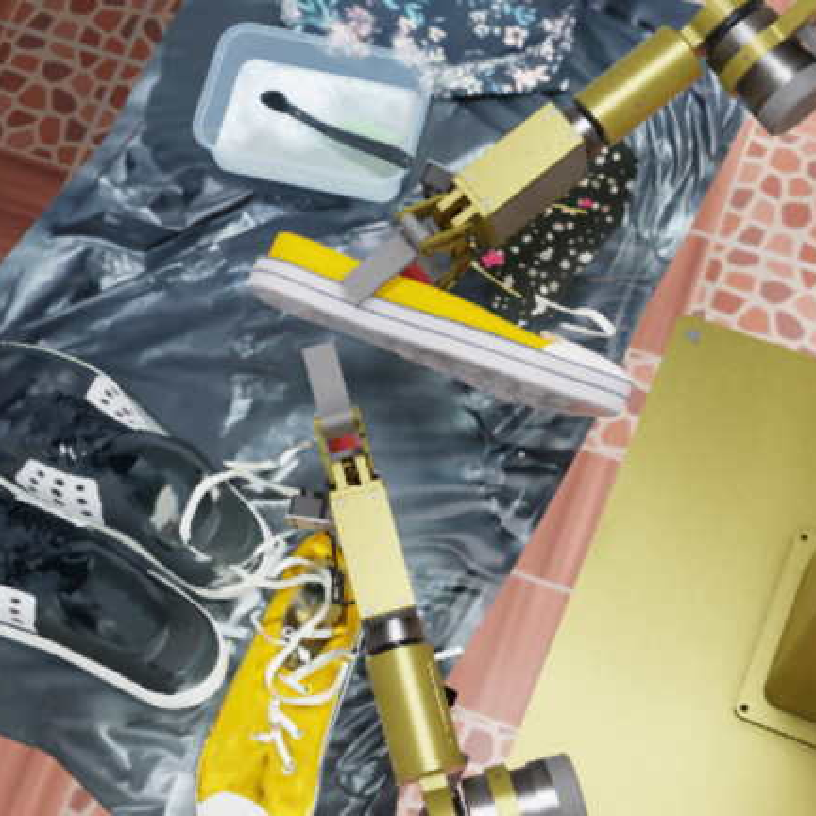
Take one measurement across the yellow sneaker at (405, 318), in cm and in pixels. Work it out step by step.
Physical span ≈ 29.4 cm
Endpoints: (257, 260), (625, 404)
Apparent span = √((625 - 257)² + (404 - 260)²) = 395 px
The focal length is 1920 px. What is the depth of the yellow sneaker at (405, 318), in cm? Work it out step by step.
Distance = focal length · physical span / apparent span = 1920 · 29.4 / 395 = 142.9 cm
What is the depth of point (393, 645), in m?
1.336
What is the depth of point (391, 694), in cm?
131.5
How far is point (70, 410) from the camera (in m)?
1.582
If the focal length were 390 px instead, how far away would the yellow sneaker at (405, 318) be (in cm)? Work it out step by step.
Distance = focal length · physical span / apparent span = 390 · 29.4 / 395 = 29.0 cm
